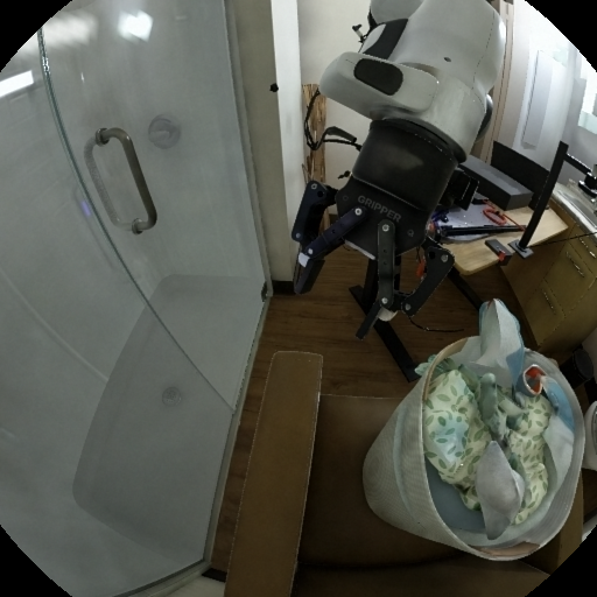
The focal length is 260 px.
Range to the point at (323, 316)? 148.0 cm
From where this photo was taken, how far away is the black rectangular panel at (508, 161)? 89.0 cm
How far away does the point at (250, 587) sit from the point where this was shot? 21.4 cm
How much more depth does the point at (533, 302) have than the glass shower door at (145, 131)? 77.4 cm
